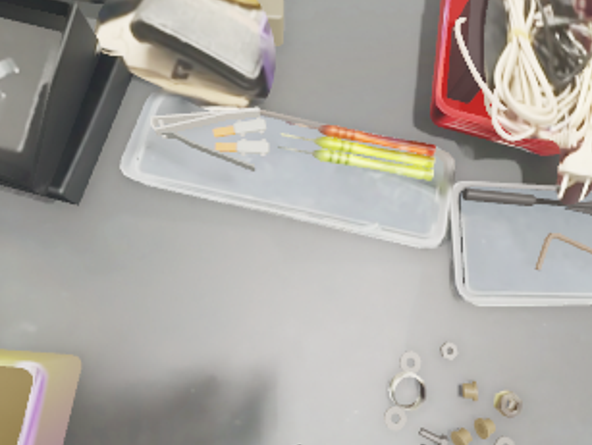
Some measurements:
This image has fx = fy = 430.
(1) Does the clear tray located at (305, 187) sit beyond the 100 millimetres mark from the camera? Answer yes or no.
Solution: Yes.
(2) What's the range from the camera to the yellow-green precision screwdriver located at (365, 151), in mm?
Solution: 335 millimetres.
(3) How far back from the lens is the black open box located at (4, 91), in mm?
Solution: 321 millimetres.
